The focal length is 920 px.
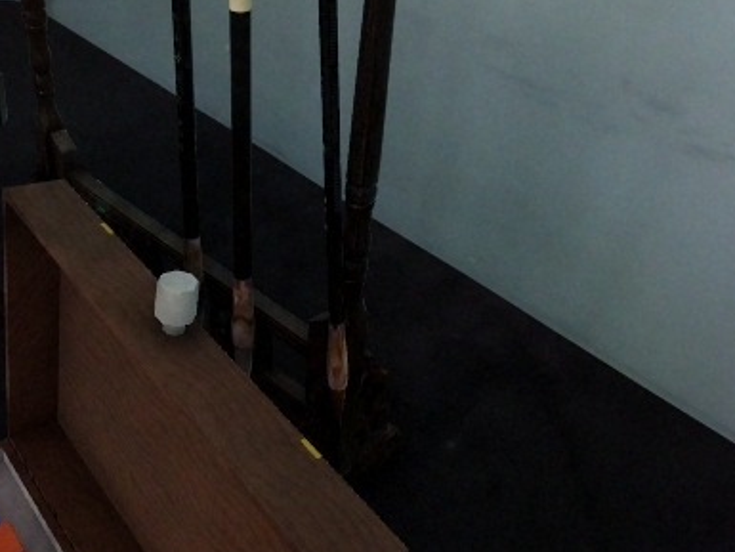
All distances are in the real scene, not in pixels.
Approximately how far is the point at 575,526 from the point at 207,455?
234 millimetres

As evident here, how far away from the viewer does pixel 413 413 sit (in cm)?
57.4

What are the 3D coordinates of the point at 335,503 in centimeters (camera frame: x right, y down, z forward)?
(-1.1, 7.4, 30.0)

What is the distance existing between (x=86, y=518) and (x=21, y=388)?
8.1 cm

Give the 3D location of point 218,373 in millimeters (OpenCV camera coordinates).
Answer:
(-56, 36, 344)

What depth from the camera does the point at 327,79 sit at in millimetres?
355

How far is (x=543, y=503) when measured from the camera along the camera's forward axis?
526mm

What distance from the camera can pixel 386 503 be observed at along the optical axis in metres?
0.517

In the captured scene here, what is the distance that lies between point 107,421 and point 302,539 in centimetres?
20.8

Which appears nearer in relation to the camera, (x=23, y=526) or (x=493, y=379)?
(x=23, y=526)

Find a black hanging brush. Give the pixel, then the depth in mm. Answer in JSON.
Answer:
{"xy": [241, 98], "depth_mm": 392}

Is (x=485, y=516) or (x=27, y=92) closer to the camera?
(x=485, y=516)

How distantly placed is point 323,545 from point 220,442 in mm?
53

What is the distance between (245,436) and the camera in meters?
0.318

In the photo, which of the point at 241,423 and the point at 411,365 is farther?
the point at 411,365

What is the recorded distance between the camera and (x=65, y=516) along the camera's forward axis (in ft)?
1.530

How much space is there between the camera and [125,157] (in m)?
0.795

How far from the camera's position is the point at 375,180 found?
1.257 feet
